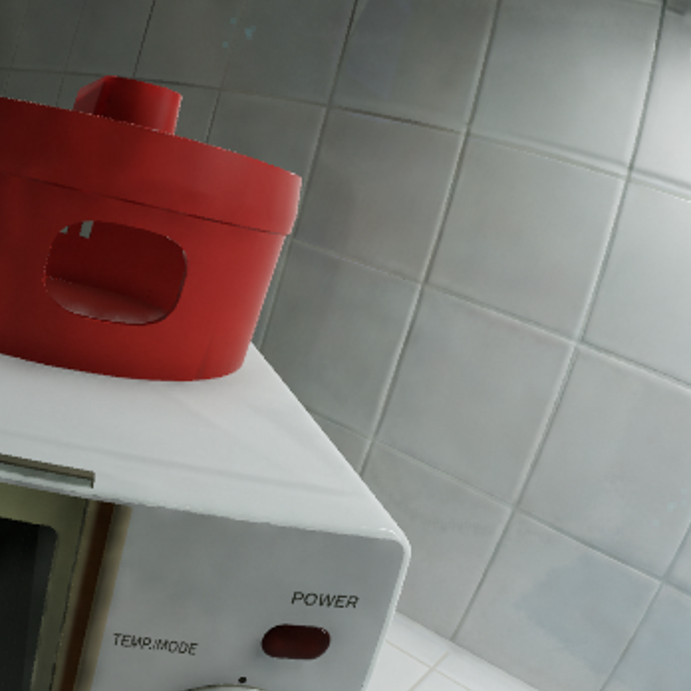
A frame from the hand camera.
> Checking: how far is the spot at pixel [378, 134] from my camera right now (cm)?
47.5 centimetres.
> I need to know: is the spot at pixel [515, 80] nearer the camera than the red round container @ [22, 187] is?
No.
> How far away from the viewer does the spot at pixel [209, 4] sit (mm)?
545 millimetres.
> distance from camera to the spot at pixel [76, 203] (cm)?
14.6 centimetres.
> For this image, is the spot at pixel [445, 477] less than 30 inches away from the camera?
Yes.
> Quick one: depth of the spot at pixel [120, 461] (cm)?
11.8 centimetres.
